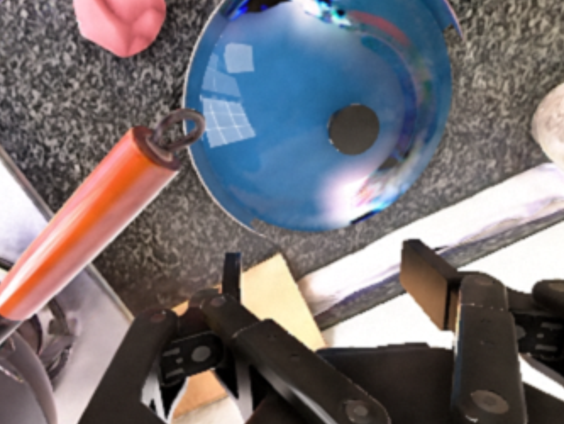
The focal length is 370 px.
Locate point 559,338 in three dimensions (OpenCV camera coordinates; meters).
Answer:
(0.080, 0.038, 0.117)

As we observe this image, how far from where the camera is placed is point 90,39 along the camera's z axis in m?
0.372

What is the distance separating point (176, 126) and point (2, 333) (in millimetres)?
280

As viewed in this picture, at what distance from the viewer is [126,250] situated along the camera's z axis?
1.525 ft

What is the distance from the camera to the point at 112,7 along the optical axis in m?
0.361

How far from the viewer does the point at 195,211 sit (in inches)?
18.11

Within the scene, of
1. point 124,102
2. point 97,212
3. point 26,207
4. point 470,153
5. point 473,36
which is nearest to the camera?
point 97,212

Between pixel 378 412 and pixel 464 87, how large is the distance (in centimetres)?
46.2

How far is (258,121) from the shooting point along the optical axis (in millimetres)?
388

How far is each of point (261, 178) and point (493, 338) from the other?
34.5 centimetres

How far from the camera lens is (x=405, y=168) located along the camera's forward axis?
44.8 centimetres

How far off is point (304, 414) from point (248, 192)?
374mm

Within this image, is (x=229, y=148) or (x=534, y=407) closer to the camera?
(x=534, y=407)

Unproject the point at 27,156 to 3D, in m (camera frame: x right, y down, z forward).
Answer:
(-0.309, -0.066, 0.413)

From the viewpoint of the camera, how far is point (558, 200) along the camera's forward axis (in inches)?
19.19

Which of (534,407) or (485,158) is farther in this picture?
(485,158)

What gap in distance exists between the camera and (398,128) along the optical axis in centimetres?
40.7
